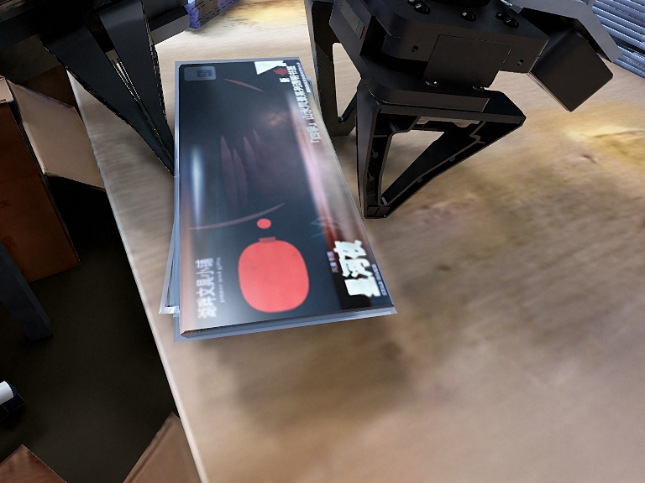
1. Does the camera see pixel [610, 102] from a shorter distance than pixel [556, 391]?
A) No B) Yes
A
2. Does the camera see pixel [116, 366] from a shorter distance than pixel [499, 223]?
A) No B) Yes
A
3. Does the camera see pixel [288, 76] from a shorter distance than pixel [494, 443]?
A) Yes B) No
B
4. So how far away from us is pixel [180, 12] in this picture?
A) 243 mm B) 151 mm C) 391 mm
A
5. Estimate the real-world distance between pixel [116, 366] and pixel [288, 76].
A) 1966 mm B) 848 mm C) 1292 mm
B
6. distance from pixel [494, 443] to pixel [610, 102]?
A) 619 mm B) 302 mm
B
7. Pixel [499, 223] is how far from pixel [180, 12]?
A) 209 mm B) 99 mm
A
